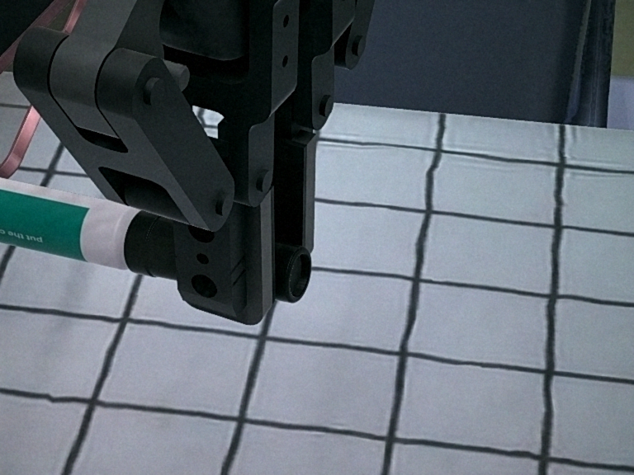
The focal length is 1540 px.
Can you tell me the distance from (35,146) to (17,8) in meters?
0.19

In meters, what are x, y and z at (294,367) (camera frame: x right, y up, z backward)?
(-0.007, -0.043, -0.505)

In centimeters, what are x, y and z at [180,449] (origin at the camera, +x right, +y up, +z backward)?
(-4.2, -6.6, -47.7)

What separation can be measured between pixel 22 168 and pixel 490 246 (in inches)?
7.07

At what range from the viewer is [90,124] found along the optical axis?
0.903 feet

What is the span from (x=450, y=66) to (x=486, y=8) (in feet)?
0.13

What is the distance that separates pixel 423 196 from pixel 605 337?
0.310 feet

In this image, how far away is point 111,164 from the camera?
29.3 cm

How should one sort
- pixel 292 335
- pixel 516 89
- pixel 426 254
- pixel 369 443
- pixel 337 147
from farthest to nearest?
pixel 516 89
pixel 337 147
pixel 426 254
pixel 292 335
pixel 369 443

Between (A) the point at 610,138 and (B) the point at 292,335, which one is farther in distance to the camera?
(A) the point at 610,138

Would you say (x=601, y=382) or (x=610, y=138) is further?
(x=610, y=138)

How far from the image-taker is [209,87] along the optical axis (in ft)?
1.02

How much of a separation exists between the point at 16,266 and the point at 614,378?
209mm

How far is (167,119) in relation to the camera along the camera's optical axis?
0.905 ft

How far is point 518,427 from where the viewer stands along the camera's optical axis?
0.49m

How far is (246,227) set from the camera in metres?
0.34

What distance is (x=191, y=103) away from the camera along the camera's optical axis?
314 mm

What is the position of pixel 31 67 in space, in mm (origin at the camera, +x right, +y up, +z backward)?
(-50, 30, -267)

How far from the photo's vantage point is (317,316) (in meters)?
0.53

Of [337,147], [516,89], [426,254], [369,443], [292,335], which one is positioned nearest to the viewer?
[369,443]

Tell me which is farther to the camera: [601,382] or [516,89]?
[516,89]

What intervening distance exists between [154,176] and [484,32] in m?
0.51

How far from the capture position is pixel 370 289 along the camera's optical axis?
0.54 meters
